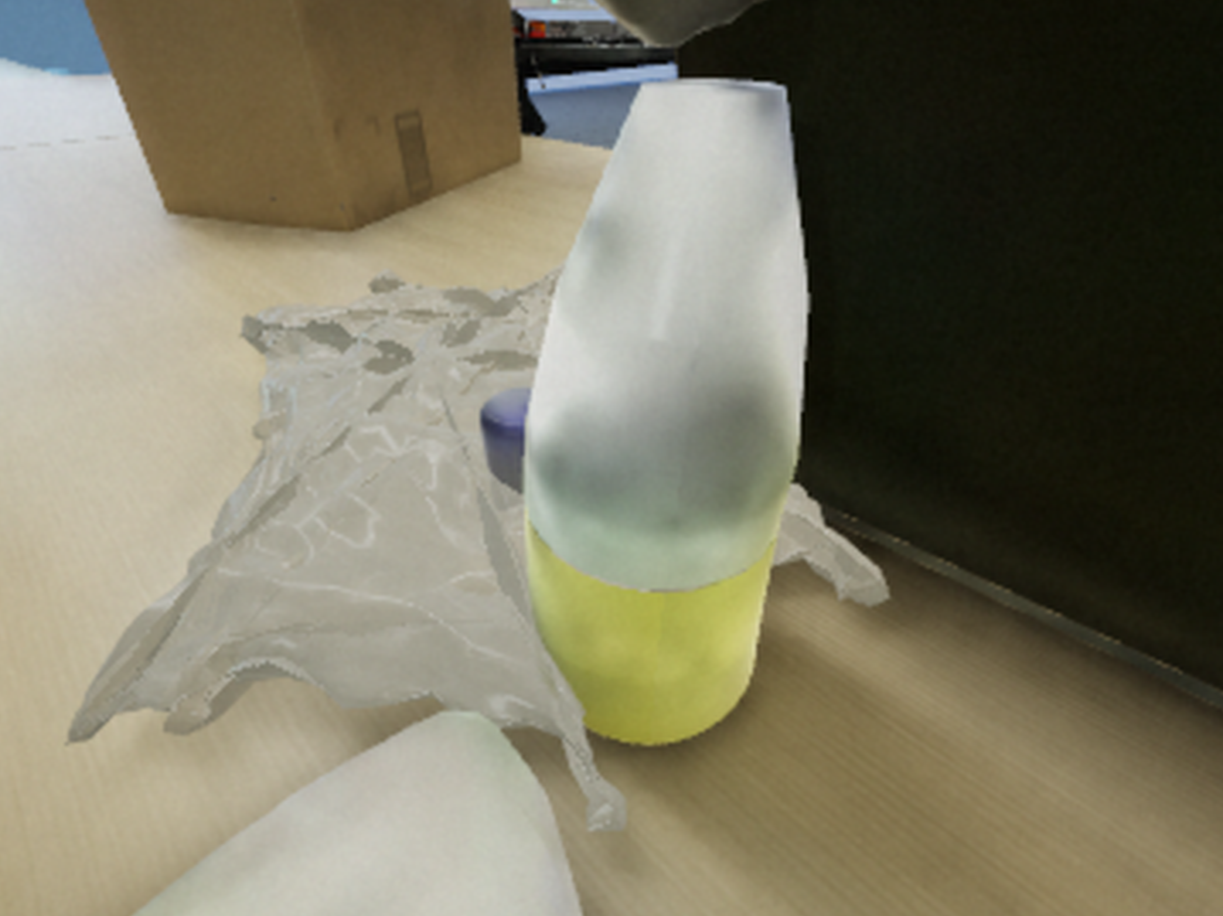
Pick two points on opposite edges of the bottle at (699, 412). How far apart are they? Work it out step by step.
Physical size: about 5.5 cm
Edge pixels: (531, 401), (800, 419)
Apparent size = sqrt((800 - 531)^2 + (419 - 401)^2) = 270 px
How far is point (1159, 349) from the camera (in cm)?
11.9
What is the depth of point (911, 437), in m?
0.171
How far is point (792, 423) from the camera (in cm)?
12.0
